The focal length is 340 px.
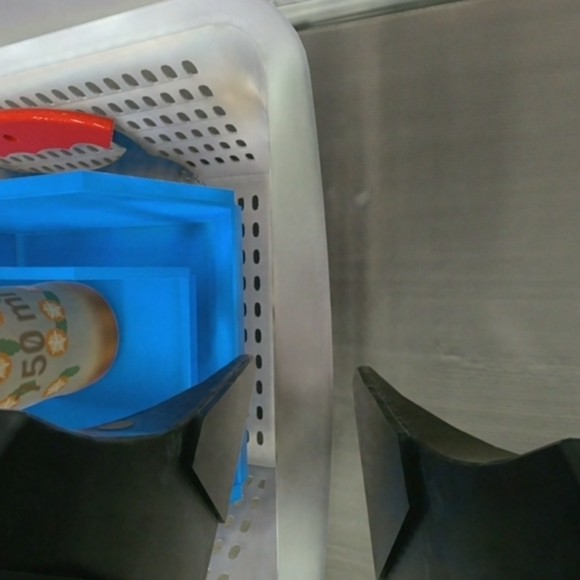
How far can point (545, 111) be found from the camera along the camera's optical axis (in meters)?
0.18

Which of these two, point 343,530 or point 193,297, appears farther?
point 343,530

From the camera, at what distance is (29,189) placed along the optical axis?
0.15 meters

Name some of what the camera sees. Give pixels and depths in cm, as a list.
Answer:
- white plastic basket [268, 75]: 11.6 cm

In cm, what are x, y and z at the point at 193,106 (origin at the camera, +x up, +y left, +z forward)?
(8.7, 4.6, 16.2)

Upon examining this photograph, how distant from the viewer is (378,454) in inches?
3.72

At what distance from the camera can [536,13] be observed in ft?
0.59

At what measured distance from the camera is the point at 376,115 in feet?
0.67

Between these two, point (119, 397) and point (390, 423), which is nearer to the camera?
point (390, 423)

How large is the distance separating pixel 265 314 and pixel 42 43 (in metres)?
0.17

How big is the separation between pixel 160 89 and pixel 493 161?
0.17 meters

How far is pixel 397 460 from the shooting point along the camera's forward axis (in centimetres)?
7.6

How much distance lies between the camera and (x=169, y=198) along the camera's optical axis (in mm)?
160

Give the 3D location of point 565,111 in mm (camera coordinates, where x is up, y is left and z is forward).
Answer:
(93, -143, 180)

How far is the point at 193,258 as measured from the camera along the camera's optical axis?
23.7 cm

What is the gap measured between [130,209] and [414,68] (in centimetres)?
17.8

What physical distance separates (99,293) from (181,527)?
0.22 m
